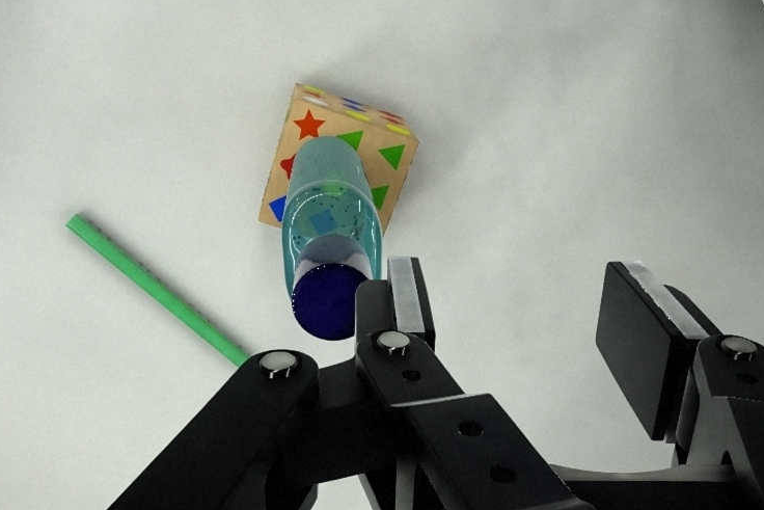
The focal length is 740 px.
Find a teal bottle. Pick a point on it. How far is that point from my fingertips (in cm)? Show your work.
Where the fingertips would meet: at (503, 301), depth ≈ 16.8 cm
Teal bottle: at (321, 181), depth ≈ 22.1 cm
Forward = object depth - fingertip depth = 22.1 - 16.8 = 5.3 cm
Right of the fingertips ≈ -4.5 cm
Down from the fingertips ≈ -3.5 cm
Straight-line distance = sqrt(forward^2 + right^2 + down^2) = sqrt(5.3^2 + (-4.5)^2 + (-3.5)^2) = 7.8 cm
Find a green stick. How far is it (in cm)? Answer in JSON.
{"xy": [134, 267], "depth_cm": 36.2}
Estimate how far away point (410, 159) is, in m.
0.30
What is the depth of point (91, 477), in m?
0.41
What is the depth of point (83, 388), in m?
0.39
